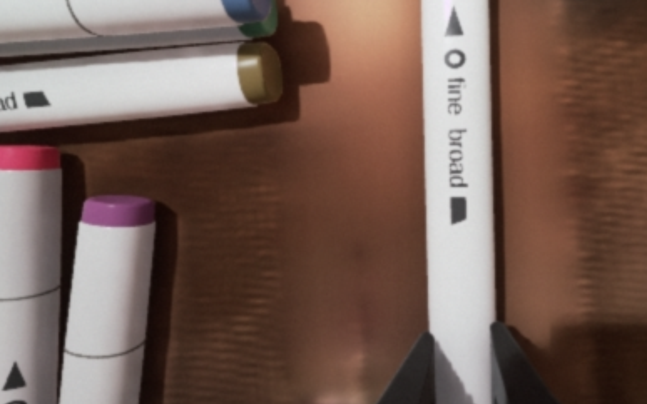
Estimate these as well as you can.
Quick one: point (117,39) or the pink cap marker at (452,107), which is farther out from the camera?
That would be point (117,39).
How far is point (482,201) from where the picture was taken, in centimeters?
Its depth is about 9.3 centimeters.
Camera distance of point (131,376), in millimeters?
Roughly 133 millimeters.
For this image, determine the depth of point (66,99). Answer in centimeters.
Estimated at 12.2 centimeters.
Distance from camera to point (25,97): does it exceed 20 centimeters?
no
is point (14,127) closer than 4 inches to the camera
no
